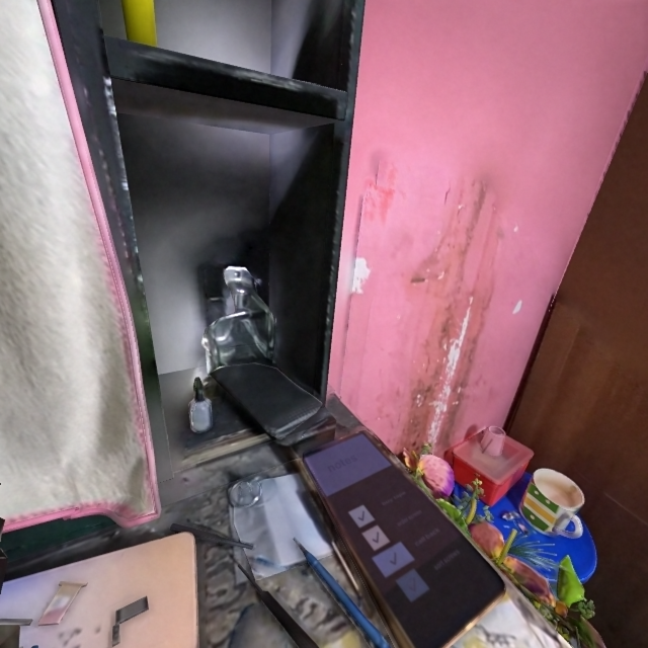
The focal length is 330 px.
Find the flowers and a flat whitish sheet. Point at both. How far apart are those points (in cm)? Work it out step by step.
Flowers: pixel (486, 530), depth ≈ 49.5 cm
Flat whitish sheet: pixel (293, 508), depth ≈ 26.4 cm
Offset across the image ≈ 31.7 cm
Depth offset = 49.5 - 26.4 = 23.1 cm
Distance = sqrt(offset across the image^2 + depth offset^2) = sqrt(31.7^2 + 23.1^2) = 39.2 cm
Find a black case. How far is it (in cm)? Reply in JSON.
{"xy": [275, 414], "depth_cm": 28.9}
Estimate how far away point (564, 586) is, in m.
0.505
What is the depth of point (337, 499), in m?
0.266
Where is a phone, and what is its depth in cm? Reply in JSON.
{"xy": [355, 481], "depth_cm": 28.4}
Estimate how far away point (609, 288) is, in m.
0.673
